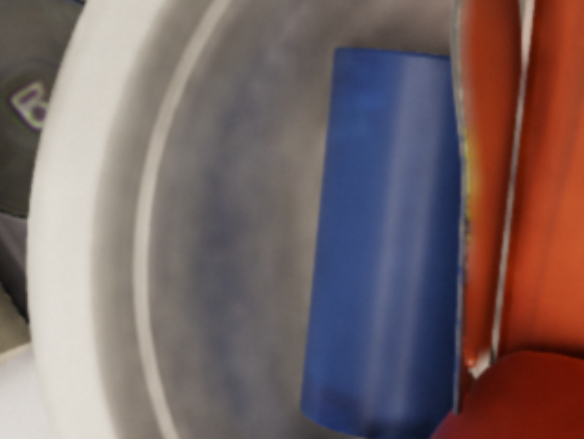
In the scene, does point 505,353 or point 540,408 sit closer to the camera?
point 540,408

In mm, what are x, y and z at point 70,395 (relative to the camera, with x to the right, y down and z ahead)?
(-28, 23, 138)

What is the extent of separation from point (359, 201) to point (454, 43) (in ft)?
0.163

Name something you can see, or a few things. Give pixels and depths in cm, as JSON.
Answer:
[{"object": "utensil", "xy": [493, 90], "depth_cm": 13.4}]

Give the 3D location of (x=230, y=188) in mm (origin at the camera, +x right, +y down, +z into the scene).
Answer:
(-9, -5, 168)

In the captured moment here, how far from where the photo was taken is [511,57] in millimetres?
149

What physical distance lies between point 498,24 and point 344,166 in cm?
3.5

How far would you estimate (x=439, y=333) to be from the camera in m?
0.163

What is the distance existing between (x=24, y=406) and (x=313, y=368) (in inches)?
2.51

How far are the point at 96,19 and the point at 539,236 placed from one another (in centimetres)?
7.1

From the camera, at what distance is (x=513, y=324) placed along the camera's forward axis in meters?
0.161

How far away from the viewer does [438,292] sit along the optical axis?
0.530 feet

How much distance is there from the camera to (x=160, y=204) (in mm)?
147

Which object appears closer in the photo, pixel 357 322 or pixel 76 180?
pixel 76 180

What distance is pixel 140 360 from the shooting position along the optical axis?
145 mm

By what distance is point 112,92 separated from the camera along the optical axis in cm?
13.3

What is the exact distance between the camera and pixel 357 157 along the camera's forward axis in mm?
162
